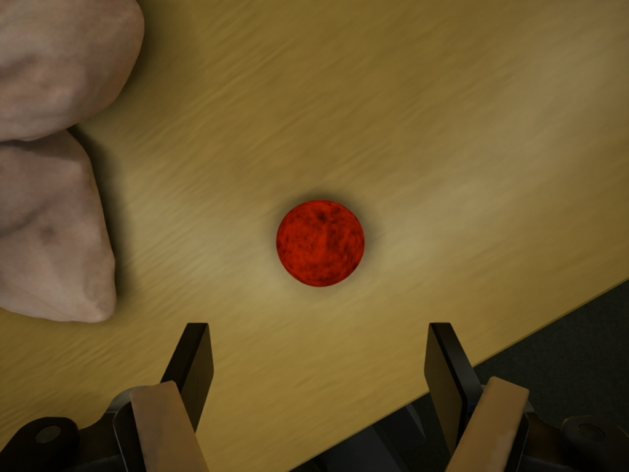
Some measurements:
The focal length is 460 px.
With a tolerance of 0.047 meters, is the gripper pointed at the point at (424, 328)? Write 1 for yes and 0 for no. 0
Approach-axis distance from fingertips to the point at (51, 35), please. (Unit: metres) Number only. 0.04
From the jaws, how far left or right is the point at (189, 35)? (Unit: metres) 0.06 left
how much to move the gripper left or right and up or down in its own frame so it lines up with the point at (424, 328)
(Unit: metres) 0.06 right, 0.06 down
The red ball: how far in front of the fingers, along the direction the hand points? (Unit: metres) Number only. 0.05
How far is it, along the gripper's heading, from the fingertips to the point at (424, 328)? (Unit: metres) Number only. 0.09
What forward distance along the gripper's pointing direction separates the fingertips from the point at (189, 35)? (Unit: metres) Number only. 0.09
